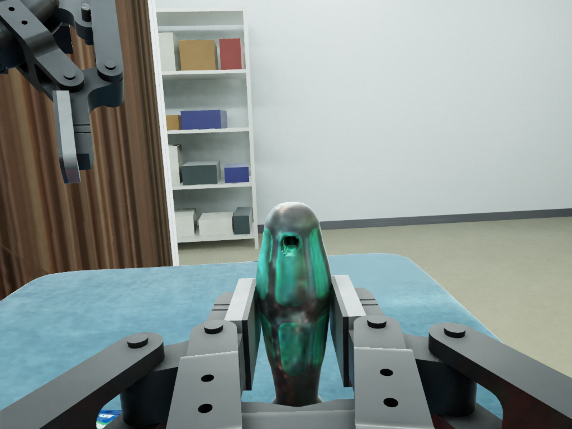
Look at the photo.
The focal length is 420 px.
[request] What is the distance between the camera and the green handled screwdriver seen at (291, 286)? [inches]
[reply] 5.3
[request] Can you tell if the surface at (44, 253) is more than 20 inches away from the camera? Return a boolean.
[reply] True
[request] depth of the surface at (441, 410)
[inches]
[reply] 4.1
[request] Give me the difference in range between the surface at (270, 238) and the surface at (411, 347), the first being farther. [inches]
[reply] 1.2
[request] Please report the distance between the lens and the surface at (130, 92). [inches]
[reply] 45.4
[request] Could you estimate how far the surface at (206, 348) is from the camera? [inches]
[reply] 4.0
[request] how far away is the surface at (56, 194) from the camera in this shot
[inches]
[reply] 41.5
